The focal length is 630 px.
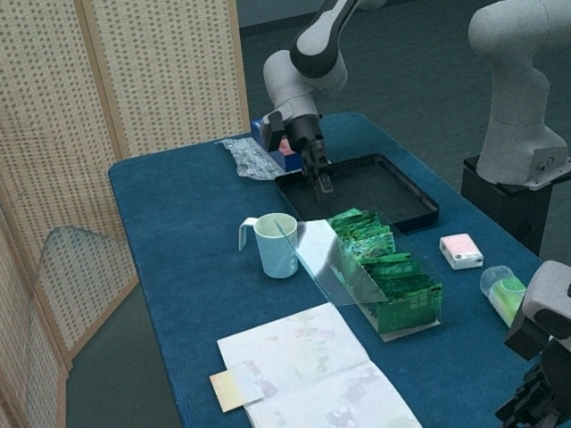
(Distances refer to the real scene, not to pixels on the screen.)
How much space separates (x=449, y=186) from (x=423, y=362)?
53.9 centimetres

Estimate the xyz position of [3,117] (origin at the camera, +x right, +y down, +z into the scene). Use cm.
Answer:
(-72.4, -24.8, 160.6)

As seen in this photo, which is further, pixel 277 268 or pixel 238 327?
pixel 277 268

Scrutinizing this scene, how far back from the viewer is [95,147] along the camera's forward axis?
6.450 feet

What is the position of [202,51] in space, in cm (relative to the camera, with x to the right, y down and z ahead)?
(-27.8, -54.3, 209.0)

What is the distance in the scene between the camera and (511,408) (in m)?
0.655

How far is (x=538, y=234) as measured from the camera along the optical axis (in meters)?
1.472

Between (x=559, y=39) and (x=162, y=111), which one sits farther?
(x=162, y=111)

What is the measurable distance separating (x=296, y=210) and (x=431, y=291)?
429 millimetres

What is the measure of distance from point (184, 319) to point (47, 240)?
90.1cm

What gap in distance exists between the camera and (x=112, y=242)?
2115 millimetres

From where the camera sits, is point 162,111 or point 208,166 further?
point 162,111

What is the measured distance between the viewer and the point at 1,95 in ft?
5.222

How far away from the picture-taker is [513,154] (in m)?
1.343

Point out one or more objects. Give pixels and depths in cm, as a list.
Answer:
- clear plastic bag [257, 167]: 149.8 cm

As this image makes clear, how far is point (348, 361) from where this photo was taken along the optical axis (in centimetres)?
97.5

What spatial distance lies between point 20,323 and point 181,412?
86.7cm

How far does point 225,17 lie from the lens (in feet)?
6.816
